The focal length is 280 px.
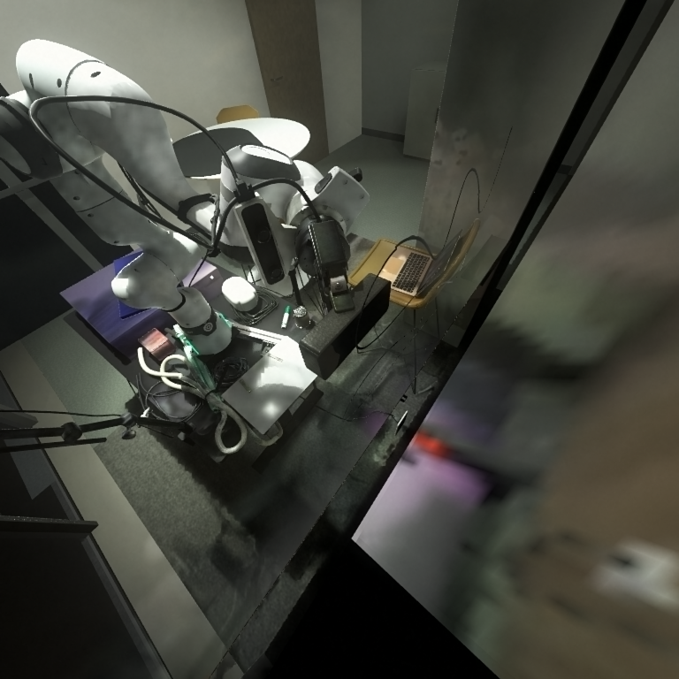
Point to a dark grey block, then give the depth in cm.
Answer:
[372,309], 30.6 cm

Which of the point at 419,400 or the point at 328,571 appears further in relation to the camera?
the point at 419,400

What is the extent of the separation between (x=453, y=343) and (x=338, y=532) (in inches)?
54.24

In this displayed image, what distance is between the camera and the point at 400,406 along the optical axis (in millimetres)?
1754

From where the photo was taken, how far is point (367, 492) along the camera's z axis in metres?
1.49

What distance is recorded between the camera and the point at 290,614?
1230 mm

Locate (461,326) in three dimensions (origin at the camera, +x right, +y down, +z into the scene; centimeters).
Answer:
(79.9, -8.4, 180.8)

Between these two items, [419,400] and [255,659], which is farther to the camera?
[419,400]

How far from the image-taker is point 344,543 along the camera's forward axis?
136.4 cm

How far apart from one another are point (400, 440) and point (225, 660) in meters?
1.22

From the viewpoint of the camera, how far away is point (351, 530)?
4.566 feet

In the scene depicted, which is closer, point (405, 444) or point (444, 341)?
point (405, 444)

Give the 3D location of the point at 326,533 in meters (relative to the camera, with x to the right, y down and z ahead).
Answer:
(-0.065, 0.982, 1.393)

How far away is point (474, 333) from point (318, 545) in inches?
65.87

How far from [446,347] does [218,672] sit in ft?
6.61

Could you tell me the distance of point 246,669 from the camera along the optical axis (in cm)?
114.2

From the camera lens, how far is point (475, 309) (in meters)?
1.65

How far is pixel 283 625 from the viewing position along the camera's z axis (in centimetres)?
121.0
